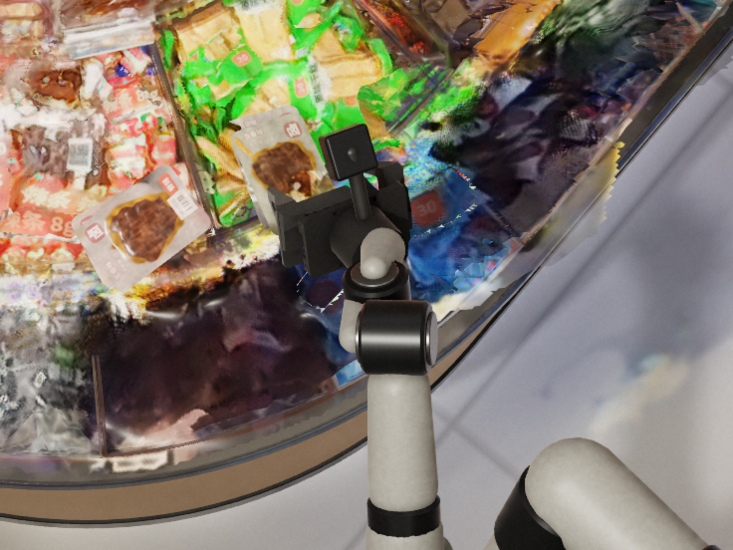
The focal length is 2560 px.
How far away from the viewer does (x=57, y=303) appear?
2.64 m

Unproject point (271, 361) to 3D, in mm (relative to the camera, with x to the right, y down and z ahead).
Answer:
(-100, 90, 2678)

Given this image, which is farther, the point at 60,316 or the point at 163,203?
the point at 60,316

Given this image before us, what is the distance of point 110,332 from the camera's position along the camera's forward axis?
2650mm

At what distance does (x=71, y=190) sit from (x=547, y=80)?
0.58 metres

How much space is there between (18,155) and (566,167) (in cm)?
65.6

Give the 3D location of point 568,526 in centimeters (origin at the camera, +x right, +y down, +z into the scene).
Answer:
(15.9, 19.9, 202.2)

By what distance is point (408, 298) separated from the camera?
2.21 metres

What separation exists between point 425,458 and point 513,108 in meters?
0.64

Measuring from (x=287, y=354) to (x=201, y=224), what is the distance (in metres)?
0.27

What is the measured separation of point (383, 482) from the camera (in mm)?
2192

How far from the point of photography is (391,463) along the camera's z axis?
7.163ft

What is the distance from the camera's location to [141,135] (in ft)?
8.01

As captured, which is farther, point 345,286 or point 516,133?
point 516,133

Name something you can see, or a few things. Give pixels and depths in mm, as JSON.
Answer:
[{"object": "snack packet", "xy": [44, 157], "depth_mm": 2406}, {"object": "loose blue packet", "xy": [444, 200], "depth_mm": 2712}]

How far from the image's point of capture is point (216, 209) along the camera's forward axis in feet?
8.13

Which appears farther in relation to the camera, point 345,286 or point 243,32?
point 243,32

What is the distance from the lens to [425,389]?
2176 millimetres
